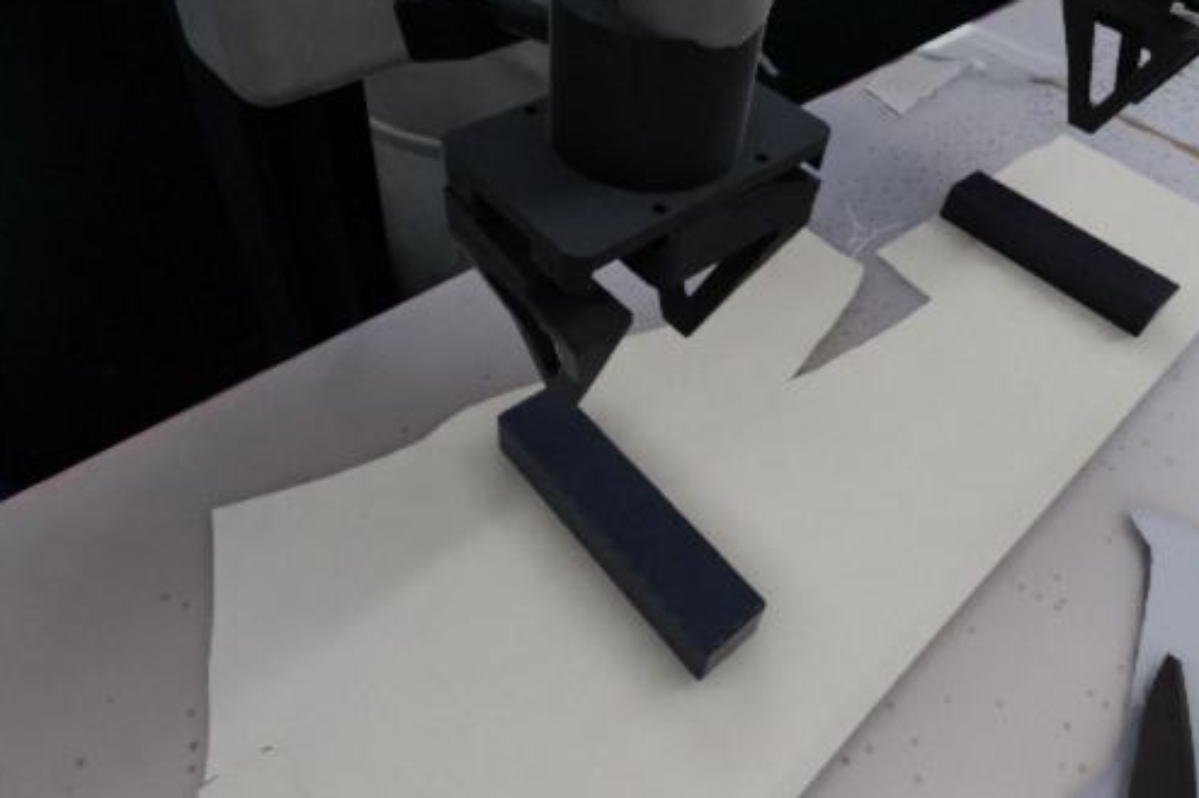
Is the black bar at (688, 566) more than 2 cm wide, edge to edge? Write 1 for yes and 0 for no.
1
